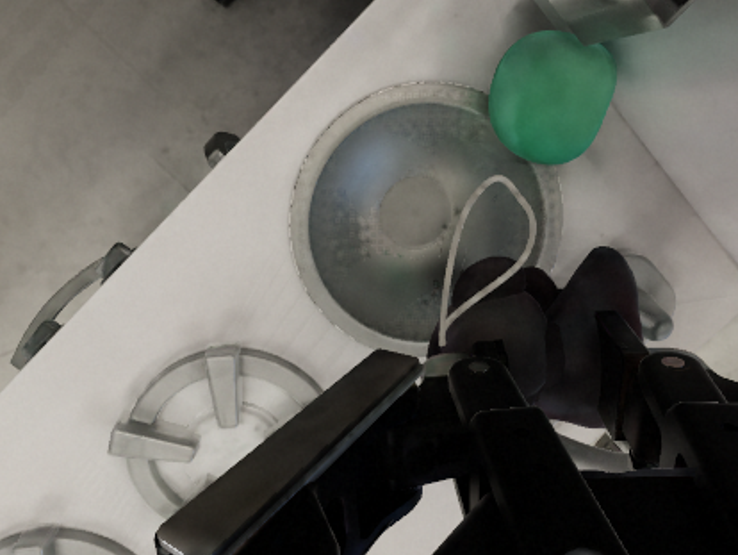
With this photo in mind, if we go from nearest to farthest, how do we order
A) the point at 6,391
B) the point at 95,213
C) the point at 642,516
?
the point at 642,516 < the point at 6,391 < the point at 95,213

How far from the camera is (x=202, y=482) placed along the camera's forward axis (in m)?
0.392

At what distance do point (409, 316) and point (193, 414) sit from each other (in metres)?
0.148

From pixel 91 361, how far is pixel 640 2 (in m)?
0.336

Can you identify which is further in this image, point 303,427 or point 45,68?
point 45,68

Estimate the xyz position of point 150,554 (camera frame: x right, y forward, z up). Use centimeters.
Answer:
(-14.4, 41.4, -18.3)

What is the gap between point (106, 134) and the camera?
77.0 cm

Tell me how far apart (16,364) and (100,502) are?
146mm

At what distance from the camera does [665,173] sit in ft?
1.234

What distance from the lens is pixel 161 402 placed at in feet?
1.240

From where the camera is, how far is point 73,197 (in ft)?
2.578

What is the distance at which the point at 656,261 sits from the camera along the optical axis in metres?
0.390

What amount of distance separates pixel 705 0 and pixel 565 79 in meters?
0.079

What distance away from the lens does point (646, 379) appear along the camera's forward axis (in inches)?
4.68

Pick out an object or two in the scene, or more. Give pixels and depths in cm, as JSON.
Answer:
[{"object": "dark toy", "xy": [551, 336], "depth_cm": 15.0}, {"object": "green toy", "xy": [549, 104], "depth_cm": 30.1}]

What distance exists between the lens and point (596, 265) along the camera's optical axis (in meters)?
0.162

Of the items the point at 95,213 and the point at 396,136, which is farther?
the point at 95,213

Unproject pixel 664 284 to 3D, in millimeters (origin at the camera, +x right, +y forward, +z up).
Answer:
(182, 379, -5)
